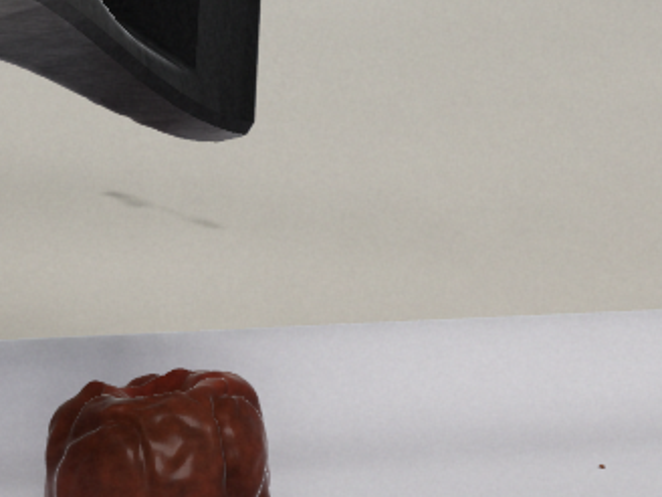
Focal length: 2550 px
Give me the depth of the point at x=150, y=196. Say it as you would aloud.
five hundred thirty-two millimetres
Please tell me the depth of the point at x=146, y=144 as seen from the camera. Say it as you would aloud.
five hundred eighty-six millimetres
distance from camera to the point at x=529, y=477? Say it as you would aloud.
three hundred fifty-six millimetres
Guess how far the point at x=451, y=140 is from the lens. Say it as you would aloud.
six hundred eleven millimetres
